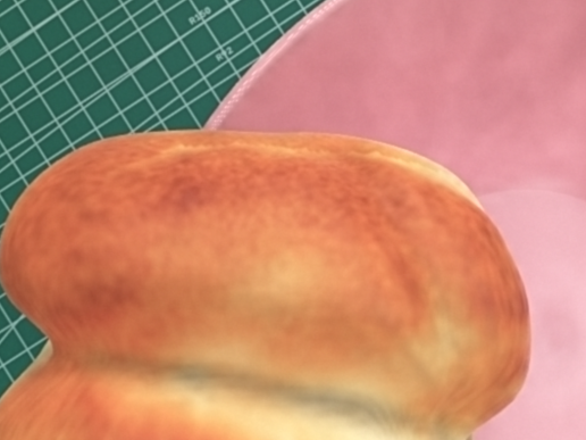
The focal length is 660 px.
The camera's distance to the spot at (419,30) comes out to 148 millimetres.
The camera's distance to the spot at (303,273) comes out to 60 millimetres.
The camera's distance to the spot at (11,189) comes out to 228 millimetres.
